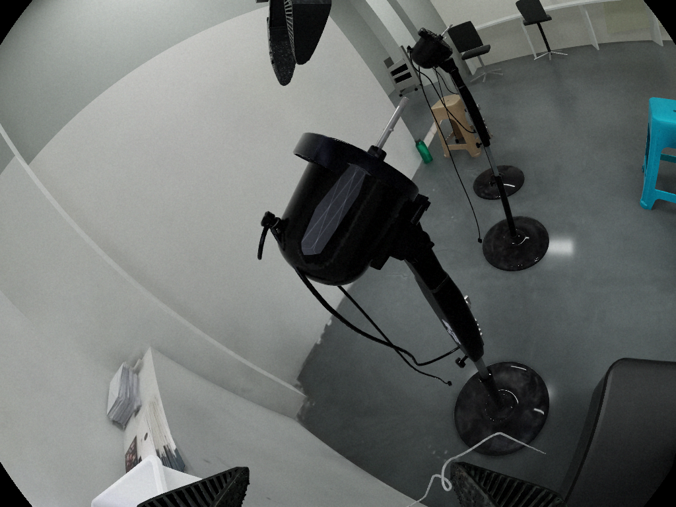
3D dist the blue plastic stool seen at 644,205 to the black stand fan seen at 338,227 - 173.0 centimetres
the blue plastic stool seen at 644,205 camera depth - 76.9 centimetres
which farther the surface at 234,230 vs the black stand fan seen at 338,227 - the surface at 234,230
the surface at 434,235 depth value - 173.5 centimetres
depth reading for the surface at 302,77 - 158.2 centimetres
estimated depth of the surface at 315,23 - 14.1 centimetres
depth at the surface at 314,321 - 168.8 centimetres
